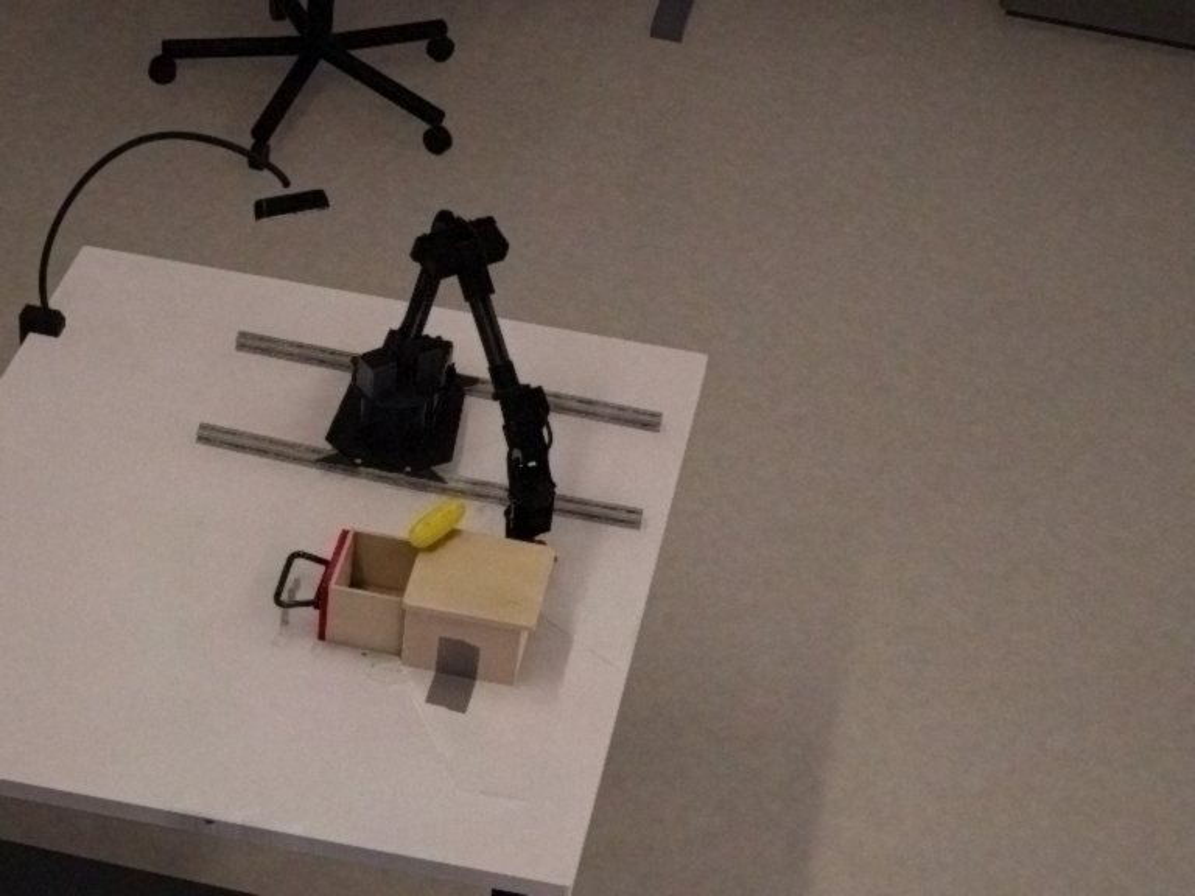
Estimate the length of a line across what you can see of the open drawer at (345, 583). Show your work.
Actual size ≈ 14.1 cm
Edges: (334, 643), (356, 529)
Size in pixels = √((356 - 334)² + (643 - 529)²) = 116 px
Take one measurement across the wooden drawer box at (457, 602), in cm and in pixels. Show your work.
Actual size ≈ 15.8 cm
Edges: (404, 592), (538, 617)
Size in pixels = √((538 - 404)² + (617 - 592)²) = 136 px
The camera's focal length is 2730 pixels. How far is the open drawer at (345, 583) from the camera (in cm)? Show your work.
Depth = focal length × actual size / size in pixels = 2730 × 14.1 / 116 = 331.8 cm
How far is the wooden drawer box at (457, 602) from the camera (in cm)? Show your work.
Depth = focal length × actual size / size in pixels = 2730 × 15.8 / 136 = 317.2 cm
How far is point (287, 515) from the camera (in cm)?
340.7
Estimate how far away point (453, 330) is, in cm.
375.7
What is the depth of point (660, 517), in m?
3.49
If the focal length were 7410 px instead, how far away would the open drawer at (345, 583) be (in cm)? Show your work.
Depth = focal length × actual size / size in pixels = 7410 × 14.1 / 116 = 900.7 cm
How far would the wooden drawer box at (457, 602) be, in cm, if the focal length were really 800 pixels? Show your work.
Depth = focal length × actual size / size in pixels = 800 × 15.8 / 136 = 92.9 cm
